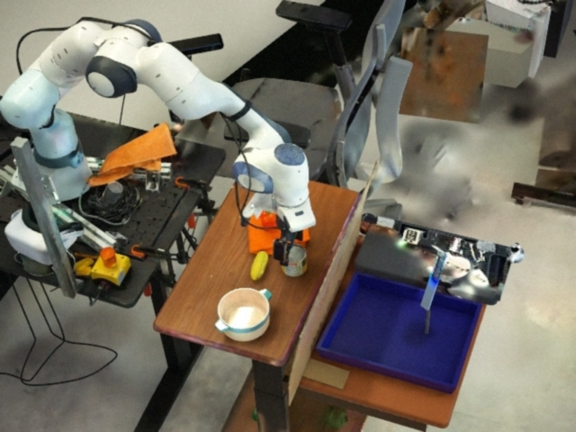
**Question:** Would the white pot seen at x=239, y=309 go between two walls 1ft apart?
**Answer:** Yes.

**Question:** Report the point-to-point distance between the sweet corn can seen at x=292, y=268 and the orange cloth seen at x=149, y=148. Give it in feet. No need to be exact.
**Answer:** 2ft.

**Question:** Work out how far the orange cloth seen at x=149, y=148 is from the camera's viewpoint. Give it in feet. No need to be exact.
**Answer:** 9ft.

